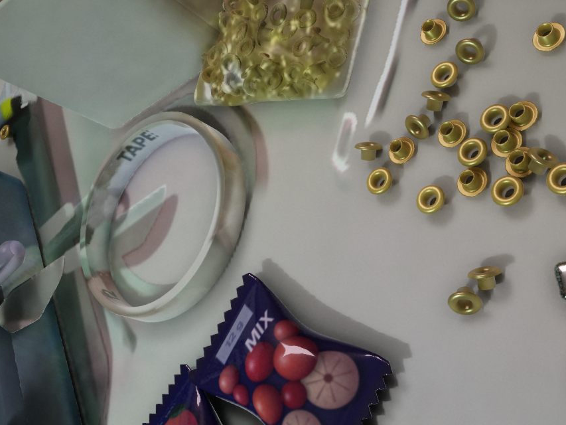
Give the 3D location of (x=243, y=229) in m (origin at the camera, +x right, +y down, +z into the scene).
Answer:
(-0.014, 0.006, 0.239)

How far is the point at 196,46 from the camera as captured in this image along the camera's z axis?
0.862ft

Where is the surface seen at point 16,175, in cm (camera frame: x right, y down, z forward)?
(-14.2, -2.0, 35.1)

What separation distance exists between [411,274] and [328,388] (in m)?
0.040

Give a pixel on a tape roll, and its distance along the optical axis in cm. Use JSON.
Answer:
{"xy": [125, 153], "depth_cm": 27.9}

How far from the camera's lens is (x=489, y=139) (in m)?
0.190

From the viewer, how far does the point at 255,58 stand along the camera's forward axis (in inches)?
9.51

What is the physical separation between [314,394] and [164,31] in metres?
0.147

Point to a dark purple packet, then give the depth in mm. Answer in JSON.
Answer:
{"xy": [286, 375], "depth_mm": 192}

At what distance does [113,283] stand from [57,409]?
0.173ft

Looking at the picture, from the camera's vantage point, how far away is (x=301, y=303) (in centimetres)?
21.4

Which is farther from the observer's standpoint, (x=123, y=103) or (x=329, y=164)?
(x=123, y=103)

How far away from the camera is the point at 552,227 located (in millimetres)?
172

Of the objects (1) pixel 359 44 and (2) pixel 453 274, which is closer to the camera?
(2) pixel 453 274

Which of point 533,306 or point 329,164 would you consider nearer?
point 533,306

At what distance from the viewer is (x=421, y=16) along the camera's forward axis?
0.715ft

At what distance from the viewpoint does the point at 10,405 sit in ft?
0.780

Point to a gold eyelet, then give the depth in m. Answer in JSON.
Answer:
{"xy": [412, 122], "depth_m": 0.201}

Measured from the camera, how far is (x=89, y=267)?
0.878 feet
